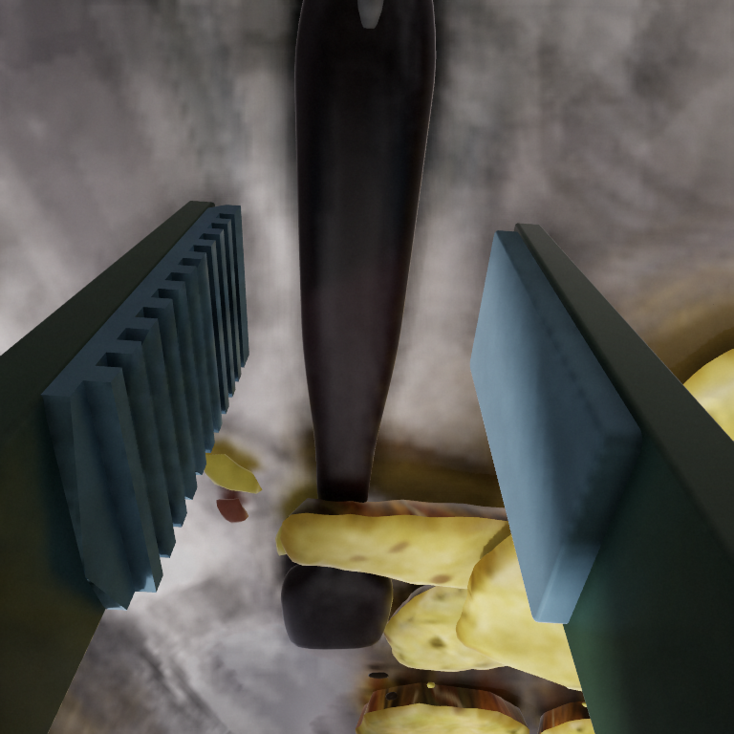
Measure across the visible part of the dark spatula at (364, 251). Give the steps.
Actual span: about 1.9 cm
Opposite edges: (299, 251), (411, 251)
Apparent span = 411 - 299 = 112 px
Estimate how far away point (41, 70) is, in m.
0.08
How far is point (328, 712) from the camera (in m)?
0.27
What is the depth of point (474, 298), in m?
0.11
